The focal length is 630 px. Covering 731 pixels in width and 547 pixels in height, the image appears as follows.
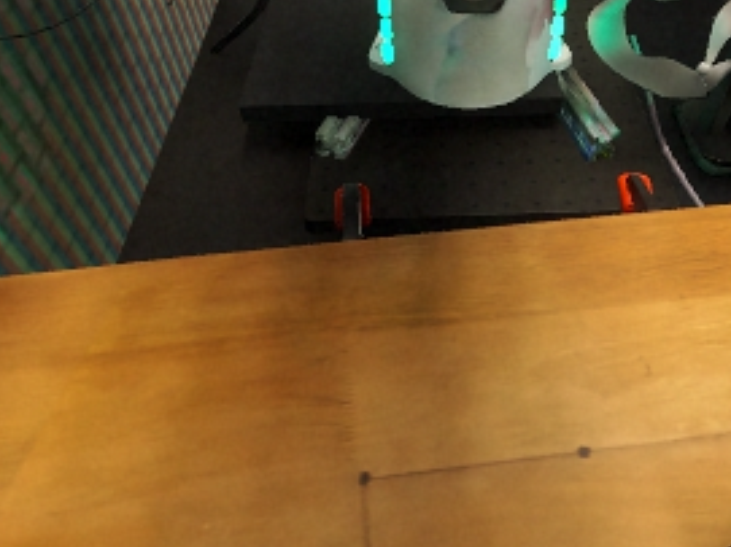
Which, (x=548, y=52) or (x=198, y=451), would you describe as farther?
(x=548, y=52)

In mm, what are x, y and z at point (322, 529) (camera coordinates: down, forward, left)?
(109, 287, 15)

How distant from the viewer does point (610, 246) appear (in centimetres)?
35.8

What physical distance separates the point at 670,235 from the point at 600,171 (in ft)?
0.573

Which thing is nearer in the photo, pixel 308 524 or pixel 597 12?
pixel 308 524

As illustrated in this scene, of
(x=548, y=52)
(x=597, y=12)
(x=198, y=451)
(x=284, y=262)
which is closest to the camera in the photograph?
(x=198, y=451)

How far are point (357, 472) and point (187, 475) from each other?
0.078m

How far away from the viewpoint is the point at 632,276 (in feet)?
1.127

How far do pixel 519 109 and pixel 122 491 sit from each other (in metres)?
0.412

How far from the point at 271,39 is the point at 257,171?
14.3 centimetres

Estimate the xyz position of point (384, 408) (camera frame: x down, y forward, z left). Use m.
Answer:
(0.064, 0.317, -0.013)

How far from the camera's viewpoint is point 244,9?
76.2 cm

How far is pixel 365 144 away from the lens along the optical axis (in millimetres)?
571

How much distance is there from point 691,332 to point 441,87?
0.300 metres

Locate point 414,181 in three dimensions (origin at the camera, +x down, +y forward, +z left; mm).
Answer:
(-81, 534, -47)

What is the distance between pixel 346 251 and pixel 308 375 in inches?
3.23

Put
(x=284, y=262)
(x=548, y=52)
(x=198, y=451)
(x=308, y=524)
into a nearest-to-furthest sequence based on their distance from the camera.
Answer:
(x=308, y=524)
(x=198, y=451)
(x=284, y=262)
(x=548, y=52)

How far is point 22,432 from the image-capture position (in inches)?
13.20

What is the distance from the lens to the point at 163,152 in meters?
0.612

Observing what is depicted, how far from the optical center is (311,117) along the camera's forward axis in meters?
0.561

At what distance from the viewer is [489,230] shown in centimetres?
37.7

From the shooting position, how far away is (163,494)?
0.307 meters
